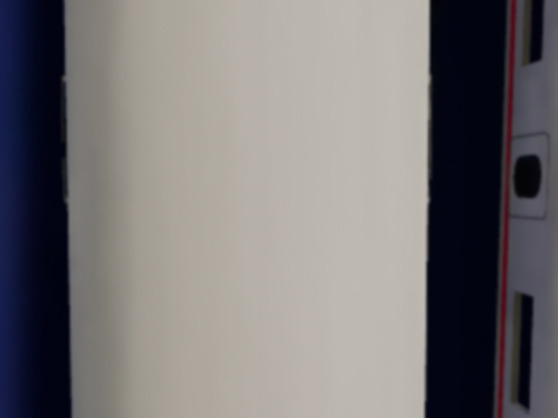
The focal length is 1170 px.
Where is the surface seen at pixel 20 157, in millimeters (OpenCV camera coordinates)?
(-38, -7, 173)

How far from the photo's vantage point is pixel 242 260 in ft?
0.297

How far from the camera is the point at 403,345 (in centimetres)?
9.7

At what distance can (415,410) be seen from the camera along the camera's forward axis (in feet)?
0.325

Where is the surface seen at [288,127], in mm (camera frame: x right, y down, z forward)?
(1, -6, 91)

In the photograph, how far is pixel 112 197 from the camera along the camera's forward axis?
94 millimetres

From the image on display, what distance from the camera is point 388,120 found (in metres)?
0.095

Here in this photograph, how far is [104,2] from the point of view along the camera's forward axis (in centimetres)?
9.4

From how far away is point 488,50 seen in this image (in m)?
0.172

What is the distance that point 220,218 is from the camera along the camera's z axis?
0.298ft

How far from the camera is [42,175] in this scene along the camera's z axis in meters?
0.173
